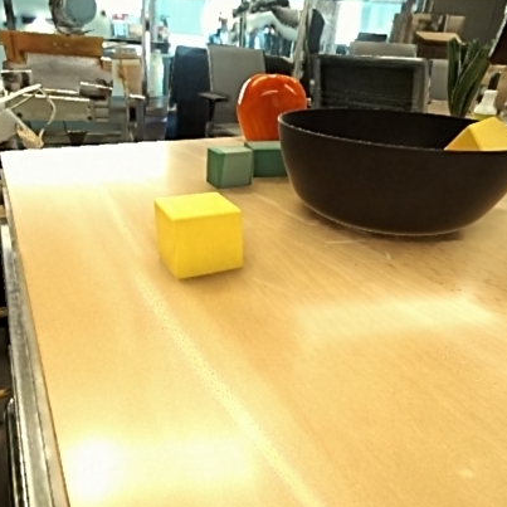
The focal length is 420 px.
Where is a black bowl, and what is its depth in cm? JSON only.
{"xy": [345, 154], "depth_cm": 24.6}
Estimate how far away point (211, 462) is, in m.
0.126
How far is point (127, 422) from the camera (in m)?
0.138
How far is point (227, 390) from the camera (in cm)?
15.2
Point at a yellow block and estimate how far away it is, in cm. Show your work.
Location: (213, 233)
Endpoints: (157, 240), (241, 231)
Size in the image = sqrt((241 - 157)^2 + (240 - 231)^2) = 84 px
Physical size ≈ 4.8 cm
Depth = focal length * physical size / size in the image = 420 * 4.8 / 84 = 24.0 cm
